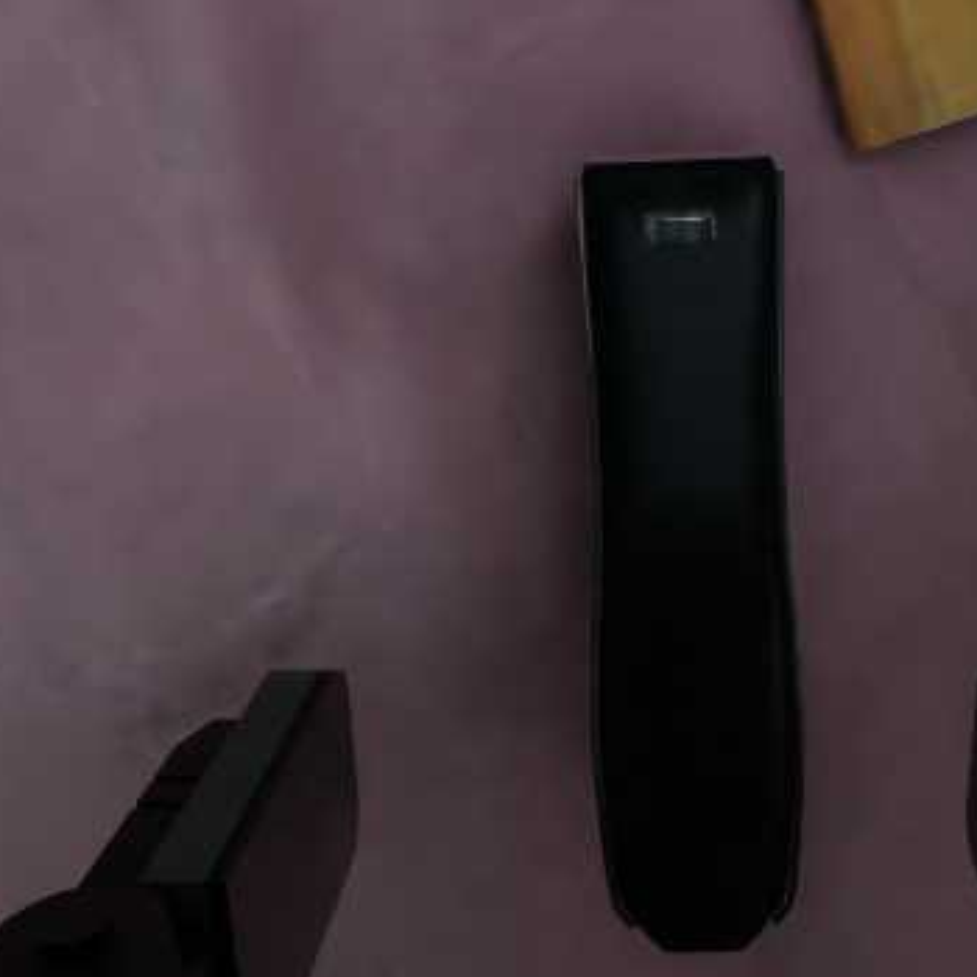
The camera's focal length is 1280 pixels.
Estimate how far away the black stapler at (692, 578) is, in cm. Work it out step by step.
Physical span: about 12.0 cm
Endpoints: (680, 151), (704, 951)
Apparent span = sqrt((704 - 680)^2 + (951 - 151)^2) = 800 px
Distance = focal length * physical span / apparent span = 1280 * 12.0 / 800 = 19.2 cm
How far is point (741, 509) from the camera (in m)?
0.18
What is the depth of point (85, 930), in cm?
8.5
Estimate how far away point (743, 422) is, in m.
0.18
